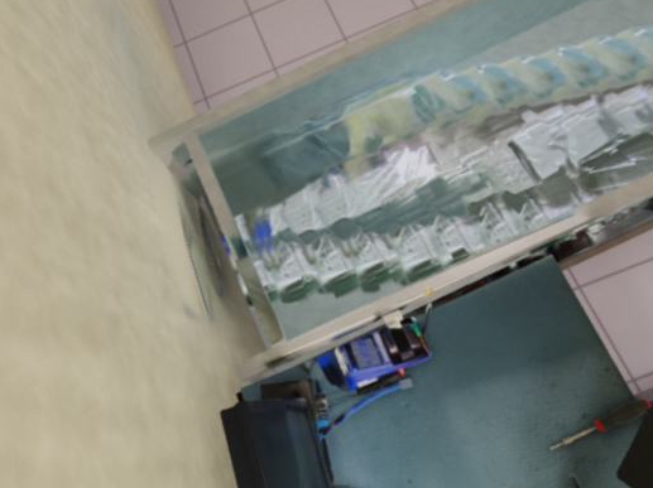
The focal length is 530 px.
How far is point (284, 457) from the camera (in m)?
0.65
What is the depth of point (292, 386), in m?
0.87
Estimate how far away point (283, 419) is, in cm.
69.8
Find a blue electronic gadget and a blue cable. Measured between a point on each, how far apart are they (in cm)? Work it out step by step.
Blue electronic gadget: at (356, 363), depth ≈ 88.1 cm
Blue cable: at (403, 383), depth ≈ 89.1 cm
Difference across the image ≈ 8.8 cm
Depth difference = 89.1 - 88.1 = 1.0 cm
Straight-line distance = sqrt(difference across the image^2 + depth difference^2) = sqrt(8.8^2 + 1.0^2) = 8.9 cm
